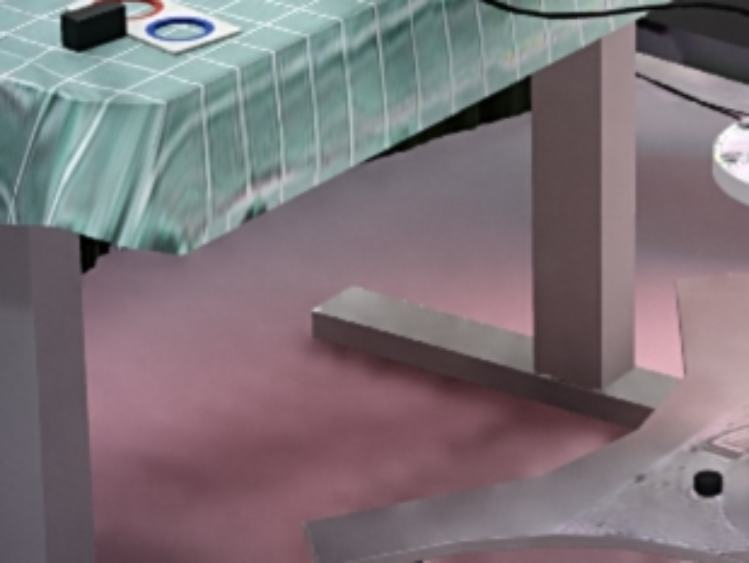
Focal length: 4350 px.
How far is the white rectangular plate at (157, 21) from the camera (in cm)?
323.1
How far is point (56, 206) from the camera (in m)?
3.04
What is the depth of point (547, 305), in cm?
419.8
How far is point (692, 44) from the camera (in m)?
5.03
